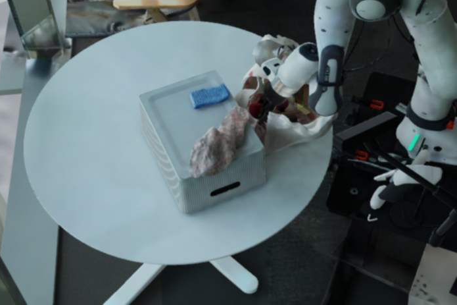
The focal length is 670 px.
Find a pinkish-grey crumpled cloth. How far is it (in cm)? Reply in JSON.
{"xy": [222, 145], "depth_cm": 186.4}
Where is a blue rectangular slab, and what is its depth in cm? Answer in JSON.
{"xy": [215, 96], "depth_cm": 203.5}
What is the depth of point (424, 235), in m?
1.893
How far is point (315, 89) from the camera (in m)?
1.890
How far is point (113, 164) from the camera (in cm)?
210.0
